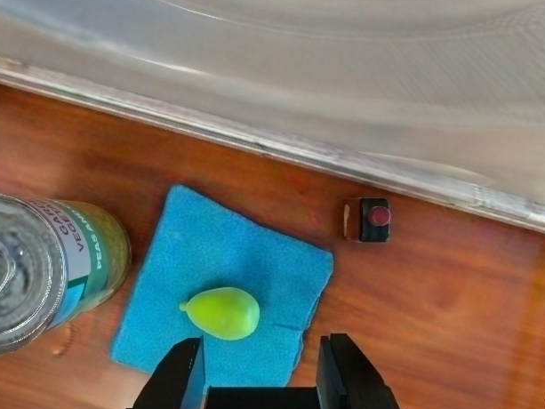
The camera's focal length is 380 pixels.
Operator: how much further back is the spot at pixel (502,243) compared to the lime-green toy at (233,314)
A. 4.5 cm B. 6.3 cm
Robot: A. 4.5 cm
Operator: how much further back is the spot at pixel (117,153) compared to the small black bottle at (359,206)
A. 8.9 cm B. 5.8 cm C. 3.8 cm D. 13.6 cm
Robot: C. 3.8 cm
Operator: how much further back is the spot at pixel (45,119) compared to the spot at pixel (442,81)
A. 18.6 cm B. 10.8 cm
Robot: B. 10.8 cm
